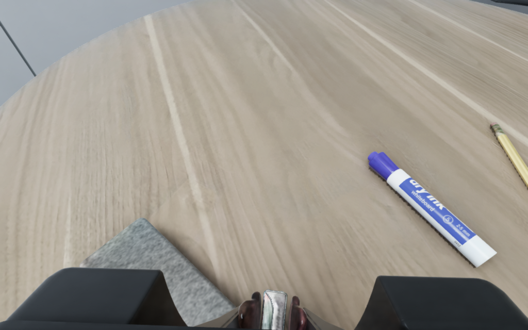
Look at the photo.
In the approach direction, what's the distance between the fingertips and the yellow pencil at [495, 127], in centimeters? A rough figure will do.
Approx. 21 centimeters.
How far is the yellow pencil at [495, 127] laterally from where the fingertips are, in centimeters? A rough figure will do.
Right by 24 centimeters.
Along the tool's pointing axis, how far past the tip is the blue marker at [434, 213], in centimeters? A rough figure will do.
Approx. 10 centimeters.
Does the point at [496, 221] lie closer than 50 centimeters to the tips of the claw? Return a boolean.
True
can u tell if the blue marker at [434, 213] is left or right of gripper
Right.
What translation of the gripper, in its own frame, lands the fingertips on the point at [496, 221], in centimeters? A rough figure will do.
Right by 19 centimeters; down by 1 centimeter; forward by 11 centimeters.
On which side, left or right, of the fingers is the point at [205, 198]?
Left.
